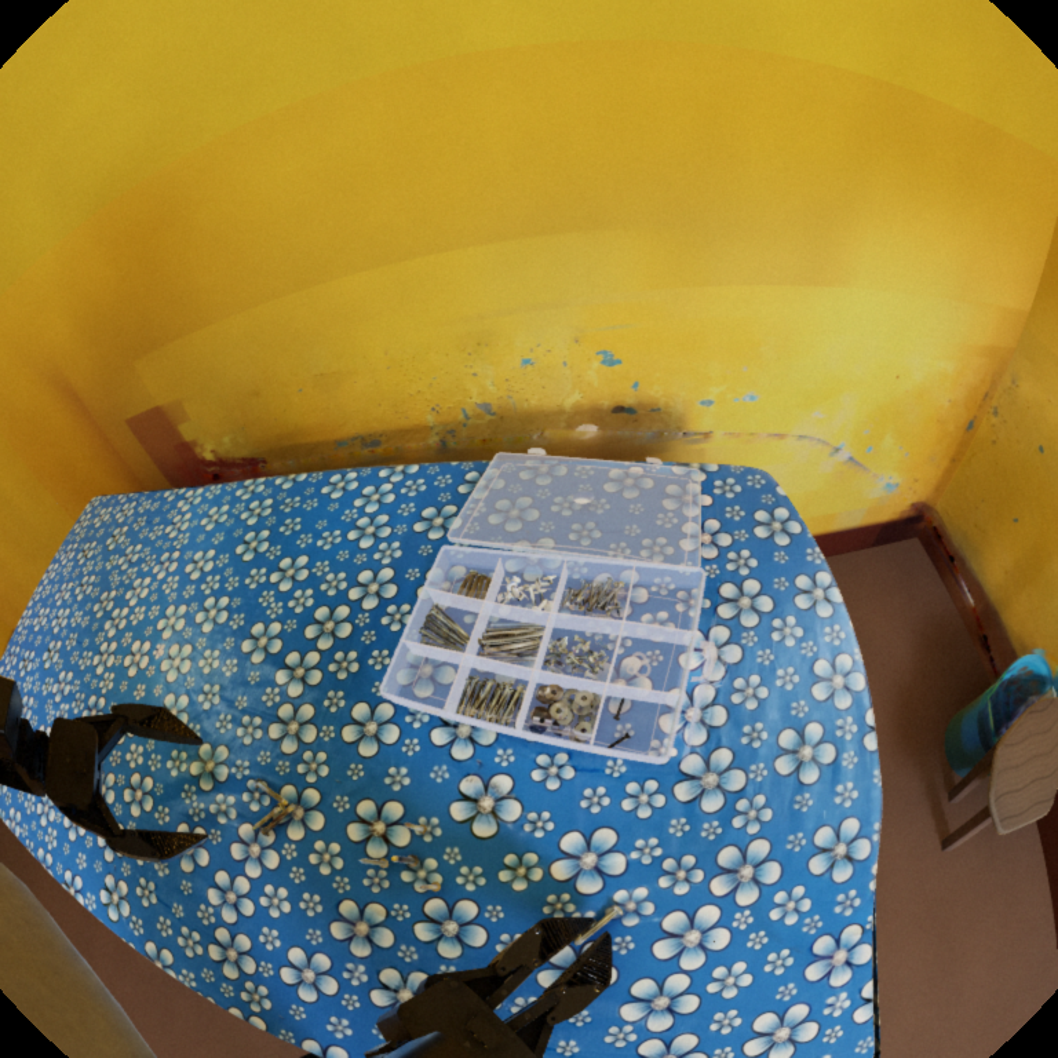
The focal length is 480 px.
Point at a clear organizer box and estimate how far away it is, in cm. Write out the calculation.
Pixel: (597, 510)
Edges: (434, 563), (698, 622)
Apparent size = √((698 - 434)² + (622 - 563)²) = 271 px
Actual size ≈ 28.7 cm
Distance from the camera = focal length × actual size / apparent size = 480 × 28.7 / 271 = 50.8 cm
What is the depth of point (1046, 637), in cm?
69.1
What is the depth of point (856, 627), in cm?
111.9
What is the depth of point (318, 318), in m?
0.659
